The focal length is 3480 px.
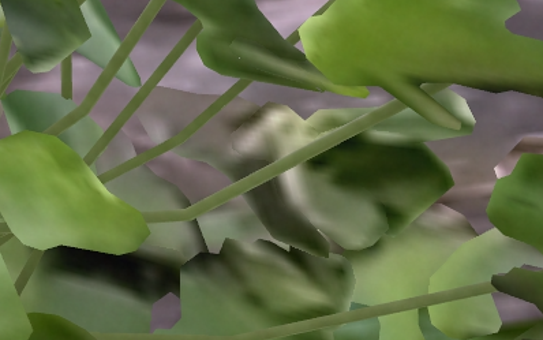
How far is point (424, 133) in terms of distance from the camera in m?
0.601

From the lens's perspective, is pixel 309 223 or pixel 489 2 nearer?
pixel 489 2

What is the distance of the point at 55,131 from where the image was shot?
19.32 inches

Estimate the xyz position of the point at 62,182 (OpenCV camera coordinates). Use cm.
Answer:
(-2.6, 0.1, 42.5)

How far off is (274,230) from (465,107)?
48 millimetres

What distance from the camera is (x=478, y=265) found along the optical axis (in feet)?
1.963

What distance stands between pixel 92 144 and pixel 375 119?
4.93 inches

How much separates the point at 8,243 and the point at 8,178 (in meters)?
0.147

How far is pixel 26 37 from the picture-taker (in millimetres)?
417

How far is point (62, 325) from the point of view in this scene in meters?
0.435

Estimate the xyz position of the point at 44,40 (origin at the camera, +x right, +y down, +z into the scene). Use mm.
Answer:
(-27, -16, 417)

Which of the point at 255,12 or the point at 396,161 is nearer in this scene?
the point at 255,12

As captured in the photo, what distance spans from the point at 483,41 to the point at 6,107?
0.151 metres

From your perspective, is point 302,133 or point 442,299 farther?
point 302,133

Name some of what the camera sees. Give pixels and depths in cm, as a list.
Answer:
- green leafy weed (393,44): 41.6 cm

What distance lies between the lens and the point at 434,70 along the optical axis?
0.415 metres

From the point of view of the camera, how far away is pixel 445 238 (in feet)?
2.008

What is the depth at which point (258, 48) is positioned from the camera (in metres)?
0.494
